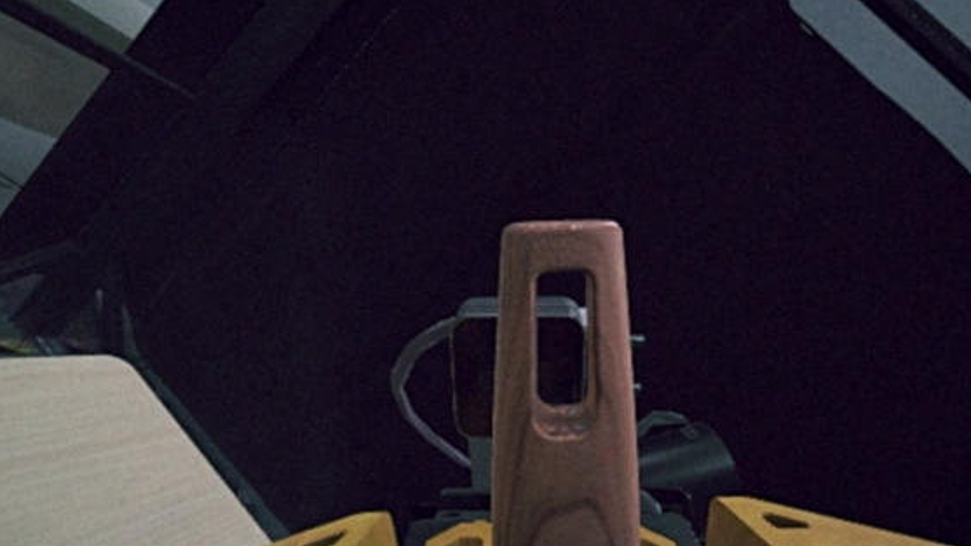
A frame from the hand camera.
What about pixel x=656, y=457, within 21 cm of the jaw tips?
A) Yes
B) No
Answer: A)
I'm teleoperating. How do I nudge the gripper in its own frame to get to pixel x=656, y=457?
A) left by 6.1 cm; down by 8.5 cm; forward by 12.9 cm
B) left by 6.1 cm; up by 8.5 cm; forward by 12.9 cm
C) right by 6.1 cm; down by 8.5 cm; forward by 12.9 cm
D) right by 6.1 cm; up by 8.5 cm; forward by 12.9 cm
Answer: C)
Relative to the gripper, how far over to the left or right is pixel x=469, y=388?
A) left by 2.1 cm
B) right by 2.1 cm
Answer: A)
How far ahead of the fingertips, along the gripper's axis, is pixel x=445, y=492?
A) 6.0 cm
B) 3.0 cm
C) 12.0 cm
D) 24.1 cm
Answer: A)
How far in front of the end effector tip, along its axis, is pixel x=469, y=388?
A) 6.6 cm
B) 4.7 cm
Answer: A)
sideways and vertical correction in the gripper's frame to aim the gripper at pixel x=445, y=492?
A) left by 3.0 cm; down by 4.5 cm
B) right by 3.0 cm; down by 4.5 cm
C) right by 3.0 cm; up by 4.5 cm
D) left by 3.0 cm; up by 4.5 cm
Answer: A)
